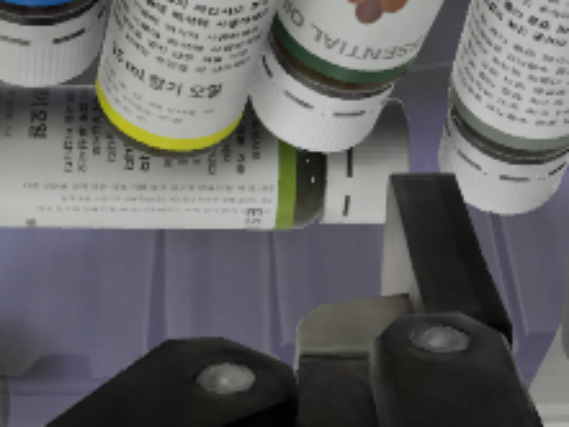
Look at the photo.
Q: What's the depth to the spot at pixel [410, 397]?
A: Approximately 4.6 inches.
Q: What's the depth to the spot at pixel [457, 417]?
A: Approximately 4.5 inches.
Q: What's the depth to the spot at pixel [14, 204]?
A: Approximately 9.5 inches.
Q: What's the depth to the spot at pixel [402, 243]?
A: Approximately 6.0 inches.
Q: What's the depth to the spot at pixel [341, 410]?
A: Approximately 4.9 inches.
